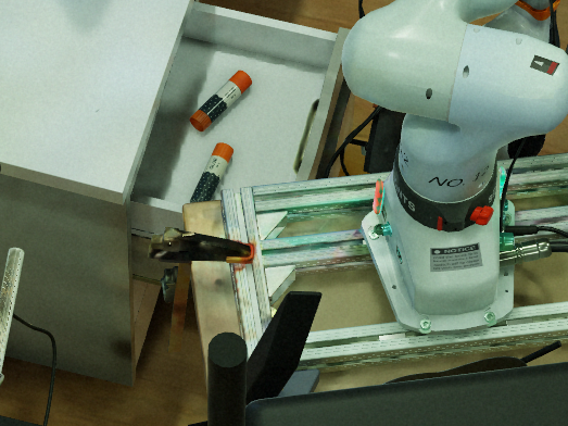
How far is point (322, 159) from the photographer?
3.77 metres

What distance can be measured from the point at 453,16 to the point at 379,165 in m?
0.64

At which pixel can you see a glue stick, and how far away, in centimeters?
(204, 118), 372.8 centimeters

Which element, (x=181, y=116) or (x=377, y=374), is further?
(x=181, y=116)

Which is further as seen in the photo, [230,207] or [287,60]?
[287,60]

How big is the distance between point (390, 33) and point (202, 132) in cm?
81.3

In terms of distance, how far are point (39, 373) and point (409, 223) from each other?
1075 millimetres

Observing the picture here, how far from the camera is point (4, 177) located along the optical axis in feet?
11.80

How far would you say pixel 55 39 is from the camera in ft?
11.56

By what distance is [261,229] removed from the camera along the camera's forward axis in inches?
130.21

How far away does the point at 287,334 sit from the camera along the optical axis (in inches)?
121.45

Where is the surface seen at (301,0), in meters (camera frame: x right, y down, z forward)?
(0.028, -0.342, 4.434)

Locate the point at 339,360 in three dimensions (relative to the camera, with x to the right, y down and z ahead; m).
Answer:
(0.065, 0.173, 3.235)

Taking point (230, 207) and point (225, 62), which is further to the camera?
point (225, 62)

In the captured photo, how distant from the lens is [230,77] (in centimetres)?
376.6

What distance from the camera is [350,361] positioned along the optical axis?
325.4cm

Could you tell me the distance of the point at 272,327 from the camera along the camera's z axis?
309.5 cm

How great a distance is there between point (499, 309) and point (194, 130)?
67.3 cm
